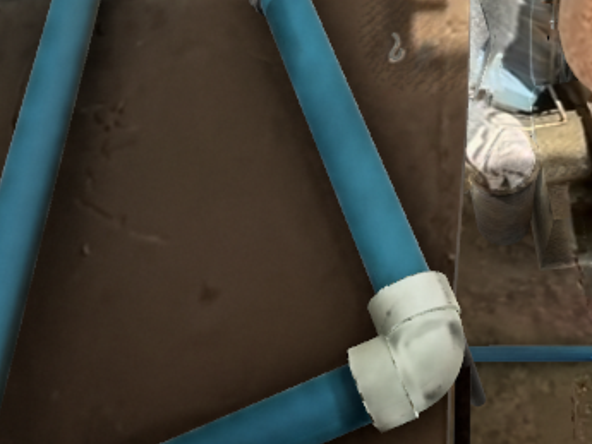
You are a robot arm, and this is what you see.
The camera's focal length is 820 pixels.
Please estimate how far the spot at 227,432 lies from the spot at 457,179. Give it in cm. 13.1 centimeters.
Distance of the spot at 235,122 from the lens (cm)? 35.8 centimeters.
Which has more distance from the camera: the spot at 464,422 or the spot at 457,179? The spot at 464,422.
Is the spot at 251,396 less than 20 centimeters out from the lens? (Y/N) N.
Find the distance between the spot at 12,331 and the camera. Give it in cm. 31.0 centimeters.
is the camera less than 54 centimeters away from the spot at 227,432
(Y/N) Y.
How far away from the viewer does the spot at 350,276 sit (cm)? 31.7 centimeters.
